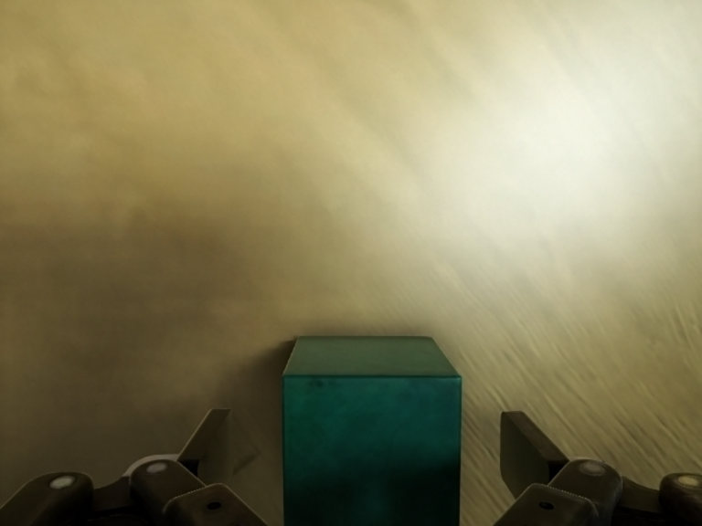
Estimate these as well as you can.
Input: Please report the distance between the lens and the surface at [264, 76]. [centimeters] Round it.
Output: About 18 centimeters from the camera.
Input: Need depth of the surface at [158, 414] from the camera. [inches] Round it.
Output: The depth is 8 inches.
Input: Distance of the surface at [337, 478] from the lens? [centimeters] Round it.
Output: That's 14 centimeters.
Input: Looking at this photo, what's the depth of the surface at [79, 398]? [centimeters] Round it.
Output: Around 19 centimeters.
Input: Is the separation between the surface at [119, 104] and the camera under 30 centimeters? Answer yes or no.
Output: Yes
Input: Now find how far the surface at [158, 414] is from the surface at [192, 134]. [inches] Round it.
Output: Close to 4 inches.
